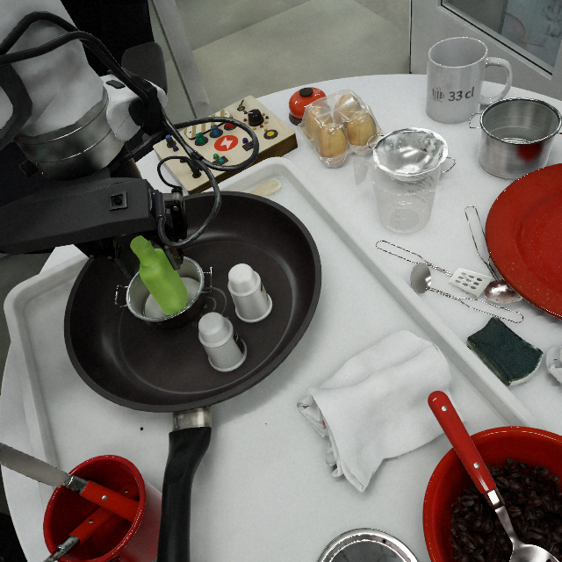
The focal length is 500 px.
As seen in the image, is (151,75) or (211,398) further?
(151,75)

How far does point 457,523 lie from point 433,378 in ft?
0.409

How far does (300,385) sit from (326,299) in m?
0.117

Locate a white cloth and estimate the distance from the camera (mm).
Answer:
[378,396], 455 mm

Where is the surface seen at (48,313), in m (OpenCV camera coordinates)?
(-0.316, 0.045, 0.681)

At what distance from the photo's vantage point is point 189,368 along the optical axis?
58.4 cm

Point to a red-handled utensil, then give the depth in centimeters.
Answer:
[451, 420], 42.5 centimeters

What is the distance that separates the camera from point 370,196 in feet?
2.327

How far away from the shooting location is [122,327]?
640 millimetres

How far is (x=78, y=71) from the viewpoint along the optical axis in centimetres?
38.7

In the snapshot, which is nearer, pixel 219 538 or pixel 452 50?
pixel 219 538

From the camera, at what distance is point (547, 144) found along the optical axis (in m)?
0.635

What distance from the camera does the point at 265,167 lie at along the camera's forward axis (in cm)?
74.7

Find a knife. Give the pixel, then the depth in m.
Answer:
(129, 511), 0.466 m

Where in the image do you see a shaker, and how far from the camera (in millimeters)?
[217,335], 526 millimeters

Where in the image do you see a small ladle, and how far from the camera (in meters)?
(417, 275), 0.599 meters

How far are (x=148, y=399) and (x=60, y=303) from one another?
0.229 metres

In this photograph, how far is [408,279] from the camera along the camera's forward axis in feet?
2.008

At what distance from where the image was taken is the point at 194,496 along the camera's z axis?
498 millimetres

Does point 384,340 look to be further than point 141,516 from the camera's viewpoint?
Yes

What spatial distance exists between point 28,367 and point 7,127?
35.7 cm

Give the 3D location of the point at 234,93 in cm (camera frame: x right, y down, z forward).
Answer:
(-21.0, -85.4, 227.8)
